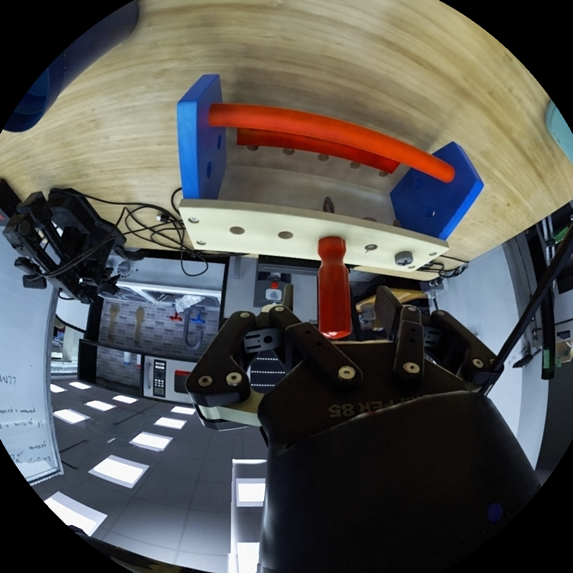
<question>Camera distance of the black cables at column 136, row 221?</question>
<answer>Approx. 34.3 centimeters.</answer>
<question>how far is the black cables at column 136, row 221 from the red screwdriver at column 335, row 245 in real life</question>
<answer>Approx. 37.3 centimeters.</answer>
<question>what's the real distance the spot at pixel column 225, row 214 to the spot at pixel column 445, row 336</question>
<answer>Approx. 17.1 centimeters.</answer>
<question>Give me the depth of the red screwdriver at column 335, row 245.</question>
<answer>Approx. 17.5 centimeters.</answer>
